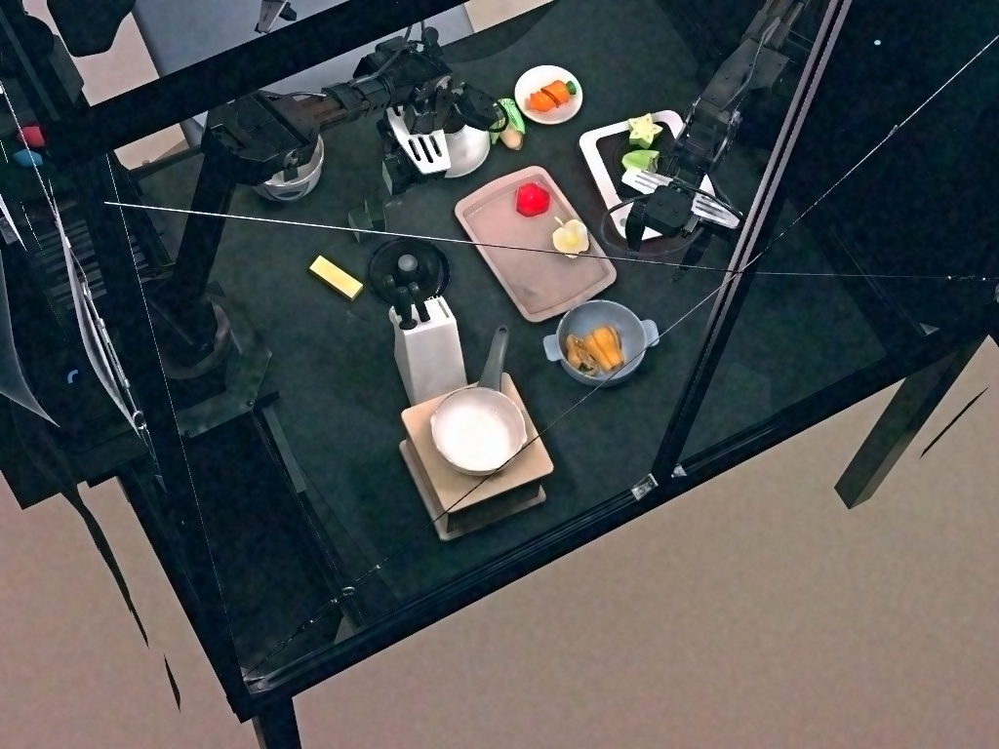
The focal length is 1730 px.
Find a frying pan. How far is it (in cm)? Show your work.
Pixel: (476, 431)
Edge pixels: (467, 387), (525, 432)
Span in pixels = sqrt((525 - 467)^2 + (432 - 387)^2) = 73 px
True span ≈ 9.4 cm
Depth = focal length * true span / span in pixels = 1730 * 9.4 / 73 = 222.8 cm
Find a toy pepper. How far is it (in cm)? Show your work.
Pixel: (603, 350)
Edge pixels: (595, 330), (616, 365)
Span in pixels = sqrt((616 - 595)^2 + (365 - 330)^2) = 41 px
True span ≈ 5.6 cm
Depth = focal length * true span / span in pixels = 1730 * 5.6 / 41 = 236.3 cm
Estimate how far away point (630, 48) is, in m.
2.57
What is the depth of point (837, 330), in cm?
239.0
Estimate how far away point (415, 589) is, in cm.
219.7
